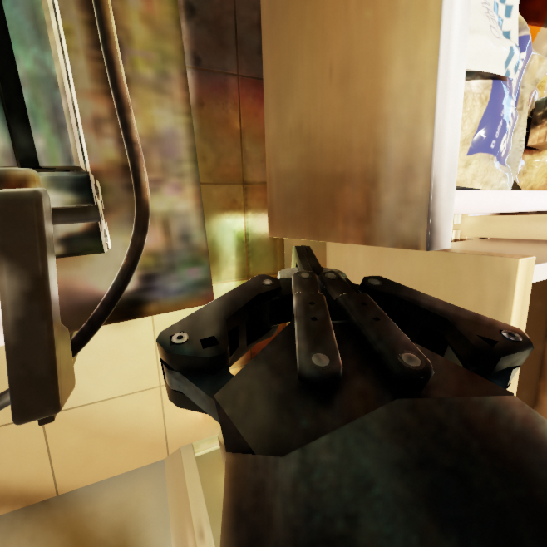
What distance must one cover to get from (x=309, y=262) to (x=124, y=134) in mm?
132

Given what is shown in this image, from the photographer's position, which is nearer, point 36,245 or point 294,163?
point 36,245

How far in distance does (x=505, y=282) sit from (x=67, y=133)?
0.875 feet

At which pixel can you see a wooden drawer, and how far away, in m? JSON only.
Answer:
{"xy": [367, 103], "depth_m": 0.166}

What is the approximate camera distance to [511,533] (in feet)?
0.100

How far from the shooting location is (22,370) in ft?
0.332

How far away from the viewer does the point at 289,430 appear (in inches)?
2.53

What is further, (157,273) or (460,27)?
(157,273)

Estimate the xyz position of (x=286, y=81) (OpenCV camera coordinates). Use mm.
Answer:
(11, -173, 245)

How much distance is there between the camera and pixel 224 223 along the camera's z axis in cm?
97.5

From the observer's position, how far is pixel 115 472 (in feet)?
3.135

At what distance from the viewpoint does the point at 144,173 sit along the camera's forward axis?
0.164m

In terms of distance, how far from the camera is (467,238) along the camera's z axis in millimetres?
479

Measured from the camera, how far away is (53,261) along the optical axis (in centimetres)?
11.2

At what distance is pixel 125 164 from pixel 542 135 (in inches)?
18.22

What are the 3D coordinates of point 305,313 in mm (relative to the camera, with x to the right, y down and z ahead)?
(10, 13, 94)

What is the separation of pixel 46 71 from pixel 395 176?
17.6 centimetres

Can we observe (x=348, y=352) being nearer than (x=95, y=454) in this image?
Yes
